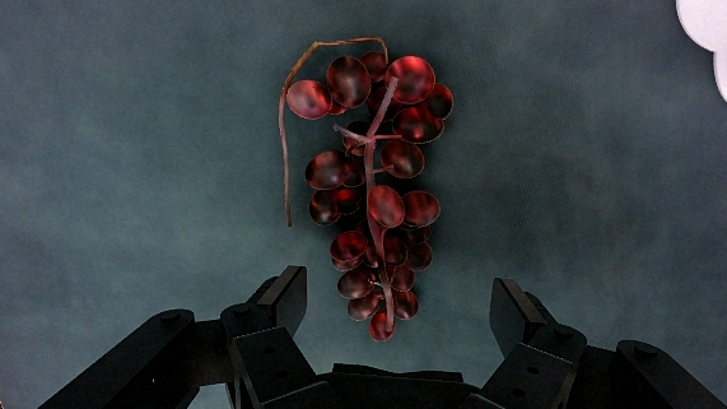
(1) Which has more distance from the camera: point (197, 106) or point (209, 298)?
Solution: Point (209, 298) is the more distant one.
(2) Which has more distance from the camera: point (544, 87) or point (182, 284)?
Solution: Point (182, 284) is the more distant one.
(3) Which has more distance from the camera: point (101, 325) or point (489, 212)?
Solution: Point (101, 325) is the more distant one.
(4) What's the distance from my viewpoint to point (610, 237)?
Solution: Maybe 193 mm.
